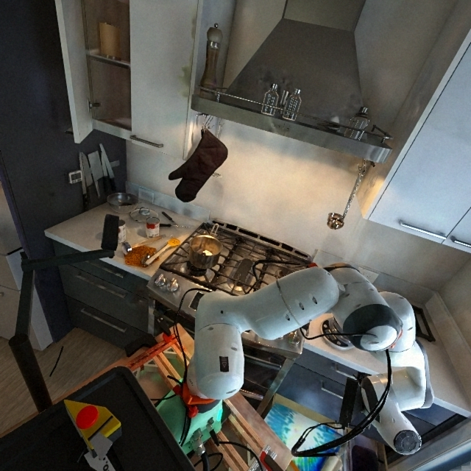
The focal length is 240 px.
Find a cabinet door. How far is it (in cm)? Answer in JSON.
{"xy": [169, 95], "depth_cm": 110.0}
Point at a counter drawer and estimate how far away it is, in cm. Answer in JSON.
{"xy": [136, 311], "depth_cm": 143.3}
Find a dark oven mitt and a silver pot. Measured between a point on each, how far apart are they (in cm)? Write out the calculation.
Dark oven mitt: at (192, 182), depth ~ 124.5 cm
Silver pot: at (214, 246), depth ~ 134.8 cm
Gap across the image ~ 34.7 cm
Depth gap = 134.8 - 124.5 = 10.3 cm
Straight-line distance = sqrt(gap across the image**2 + depth gap**2) = sqrt(34.7**2 + 10.3**2) = 36.2 cm
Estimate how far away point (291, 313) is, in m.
0.493
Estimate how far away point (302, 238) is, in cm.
156.5
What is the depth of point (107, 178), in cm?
158.8
